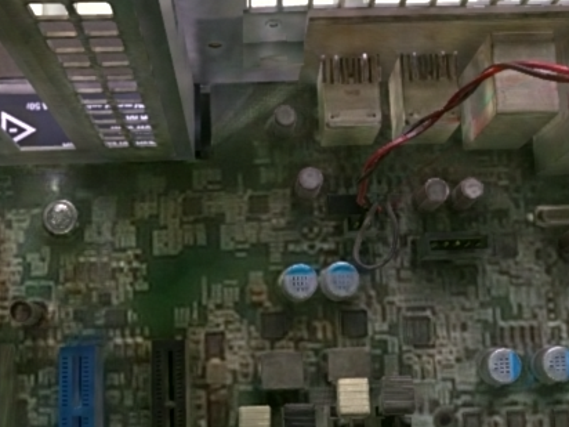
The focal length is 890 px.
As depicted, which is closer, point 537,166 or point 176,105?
point 176,105

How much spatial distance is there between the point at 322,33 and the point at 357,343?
7.0 cm

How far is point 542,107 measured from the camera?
0.19 meters

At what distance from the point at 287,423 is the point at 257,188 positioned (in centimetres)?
5.8

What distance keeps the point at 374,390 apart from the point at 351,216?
1.59 inches

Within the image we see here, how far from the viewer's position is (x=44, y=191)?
0.686ft

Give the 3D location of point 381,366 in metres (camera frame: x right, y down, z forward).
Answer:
(0.022, 0.035, 0.204)

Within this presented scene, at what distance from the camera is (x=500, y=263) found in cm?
21.0

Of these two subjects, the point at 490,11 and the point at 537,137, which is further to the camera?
the point at 537,137

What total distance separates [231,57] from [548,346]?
3.91 inches

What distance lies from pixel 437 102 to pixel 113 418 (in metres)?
0.10

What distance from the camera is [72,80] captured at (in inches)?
6.13

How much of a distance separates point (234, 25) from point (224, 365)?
0.249 ft

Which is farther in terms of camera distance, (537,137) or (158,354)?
(537,137)

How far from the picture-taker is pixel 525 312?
20.8 centimetres

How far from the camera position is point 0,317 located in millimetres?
203

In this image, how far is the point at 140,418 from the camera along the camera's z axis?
200 millimetres

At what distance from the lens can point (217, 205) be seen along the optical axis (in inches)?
8.27

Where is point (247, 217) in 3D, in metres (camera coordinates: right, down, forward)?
(-0.009, 0.001, 0.210)

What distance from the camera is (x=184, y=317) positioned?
20.5cm

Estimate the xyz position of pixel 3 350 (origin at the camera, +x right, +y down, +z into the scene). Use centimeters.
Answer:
(-6.2, 3.0, 19.3)
